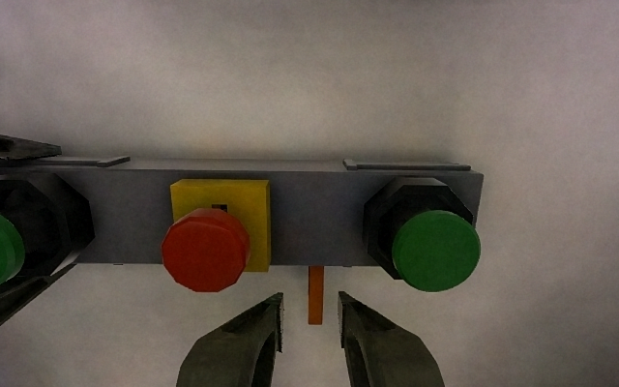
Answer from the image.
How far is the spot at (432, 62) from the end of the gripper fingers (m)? Approximately 0.145 metres.
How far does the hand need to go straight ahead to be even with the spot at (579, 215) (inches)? 1.0 inches more.
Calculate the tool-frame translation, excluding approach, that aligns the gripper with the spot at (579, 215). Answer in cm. Move 16.2 centimetres right and 4.2 centimetres up.
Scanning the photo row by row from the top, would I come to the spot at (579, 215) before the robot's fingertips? Yes.
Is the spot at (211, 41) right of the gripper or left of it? Left.
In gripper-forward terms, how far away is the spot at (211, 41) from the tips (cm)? 2.4 centimetres more.
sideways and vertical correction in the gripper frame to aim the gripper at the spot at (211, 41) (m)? It's 0.052 metres left and 0.138 metres up in the gripper's frame.
